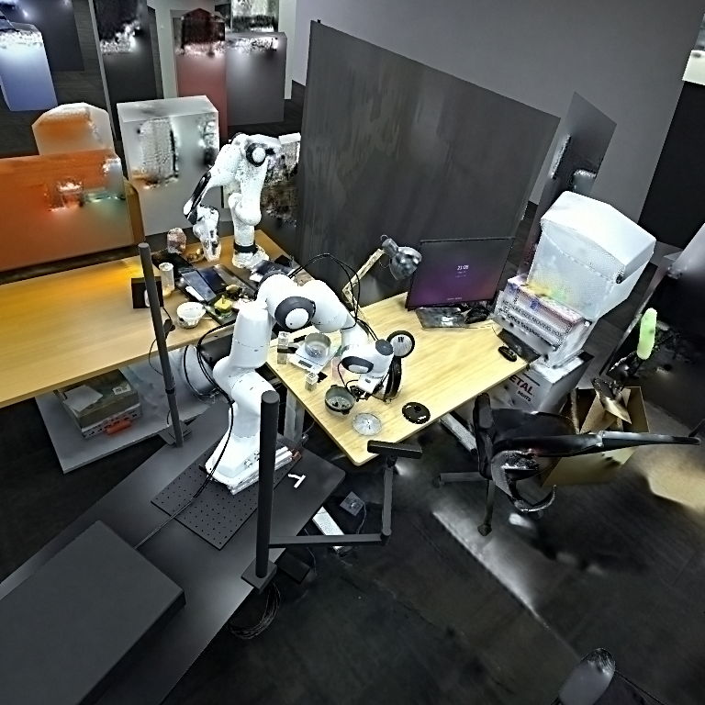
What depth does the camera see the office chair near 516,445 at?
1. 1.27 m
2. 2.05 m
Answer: 2. 2.05 m
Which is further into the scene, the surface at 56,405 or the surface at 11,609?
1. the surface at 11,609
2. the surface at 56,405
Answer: 2. the surface at 56,405
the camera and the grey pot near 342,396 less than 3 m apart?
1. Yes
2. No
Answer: 1. Yes
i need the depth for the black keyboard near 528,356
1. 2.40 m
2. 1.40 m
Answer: 1. 2.40 m
